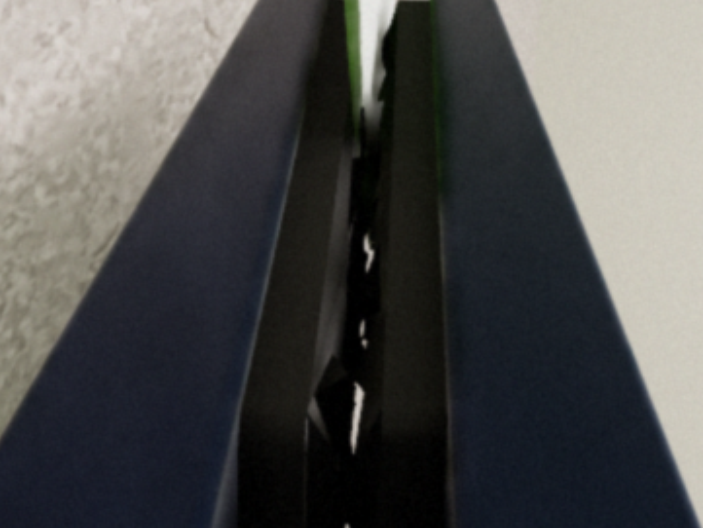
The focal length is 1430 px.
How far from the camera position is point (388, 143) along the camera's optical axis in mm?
65

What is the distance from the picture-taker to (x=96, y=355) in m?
0.043

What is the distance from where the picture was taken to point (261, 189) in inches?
2.19

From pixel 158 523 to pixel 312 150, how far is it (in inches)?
1.13

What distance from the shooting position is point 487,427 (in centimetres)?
4.0

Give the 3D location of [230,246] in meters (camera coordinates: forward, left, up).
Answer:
(0.051, 0.004, 0.001)

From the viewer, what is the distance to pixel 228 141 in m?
0.060

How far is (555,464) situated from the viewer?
38 mm

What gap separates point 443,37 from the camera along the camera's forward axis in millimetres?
76

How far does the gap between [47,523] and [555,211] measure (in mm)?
26

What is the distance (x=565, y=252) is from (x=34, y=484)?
22 millimetres

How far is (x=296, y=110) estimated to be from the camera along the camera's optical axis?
6.5 centimetres

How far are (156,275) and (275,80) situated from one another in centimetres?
2.2

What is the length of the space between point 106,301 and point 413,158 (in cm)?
1.9

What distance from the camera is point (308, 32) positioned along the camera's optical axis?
76 millimetres

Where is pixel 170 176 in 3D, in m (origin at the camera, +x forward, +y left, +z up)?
(0.057, 0.007, 0.003)

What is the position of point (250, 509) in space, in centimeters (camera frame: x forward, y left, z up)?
(4.3, 0.3, -0.7)

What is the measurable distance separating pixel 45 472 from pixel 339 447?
1.3 cm
